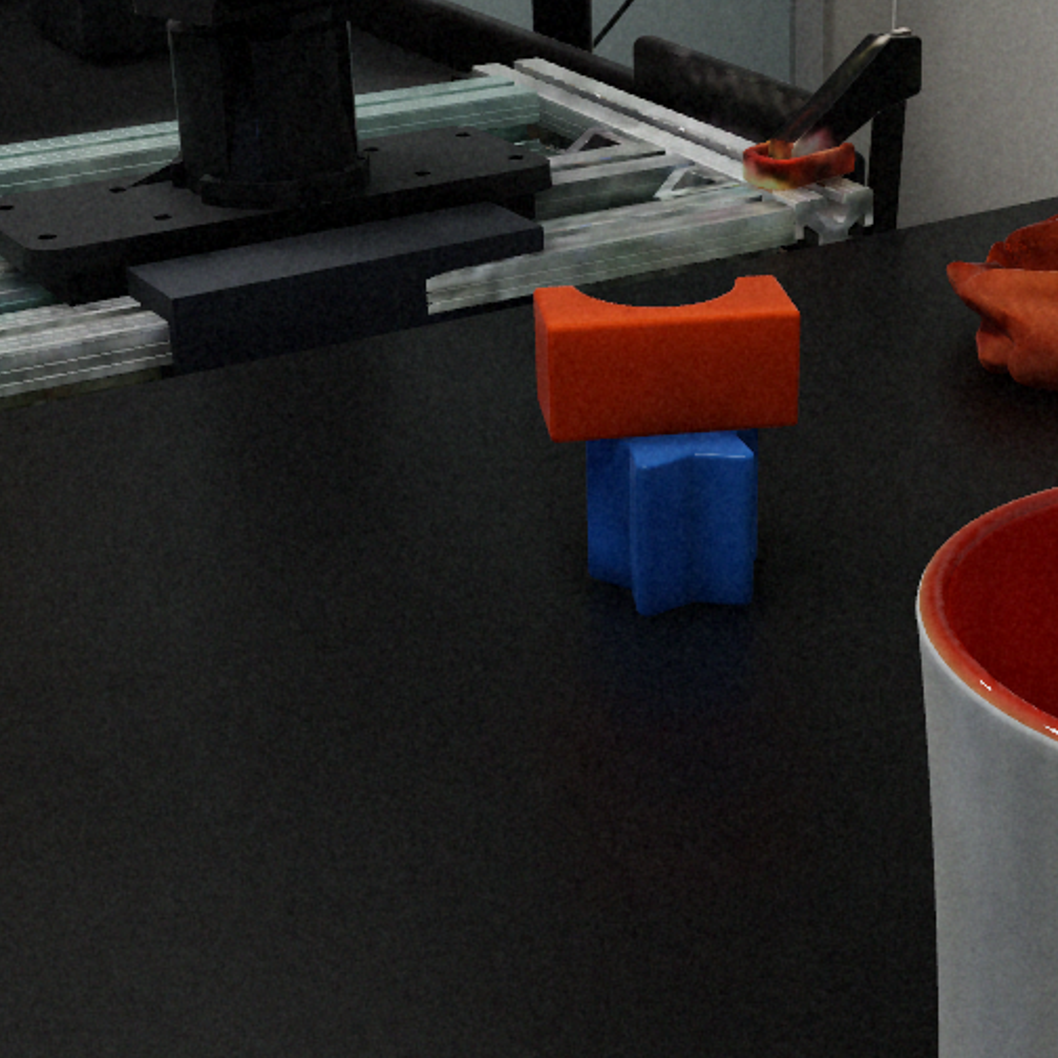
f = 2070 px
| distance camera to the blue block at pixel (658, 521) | 19.2 inches |
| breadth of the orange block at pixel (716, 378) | 1.2 inches |
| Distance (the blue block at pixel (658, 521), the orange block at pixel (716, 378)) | 1.4 inches |
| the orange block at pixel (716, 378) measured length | 2.5 inches |
